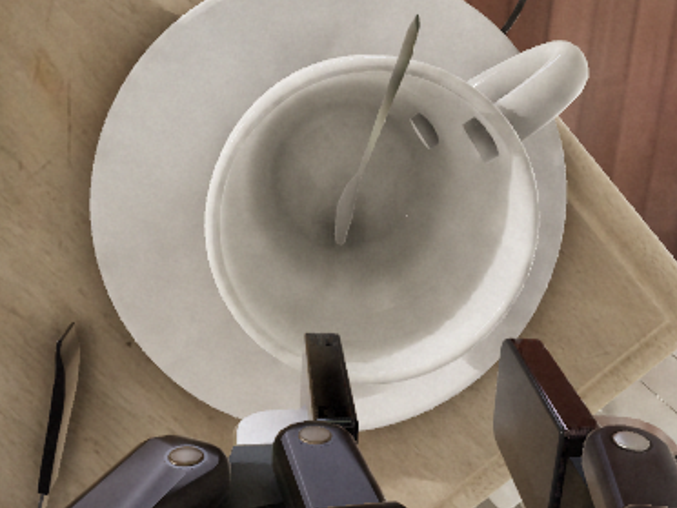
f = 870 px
**Question:** Looking at this photo, what's the depth of the spot at pixel (241, 410)? I need it in inches. Roughly is fine. Number only.
**Answer:** 14

**Question:** Please identify which of the spot at pixel (637, 68) and the metal utensil at pixel (412, 35) is nearest the camera.
**Answer:** metal utensil at pixel (412, 35)

**Question:** More than 30 in between the camera and the spot at pixel (348, 250)?
**Answer:** No

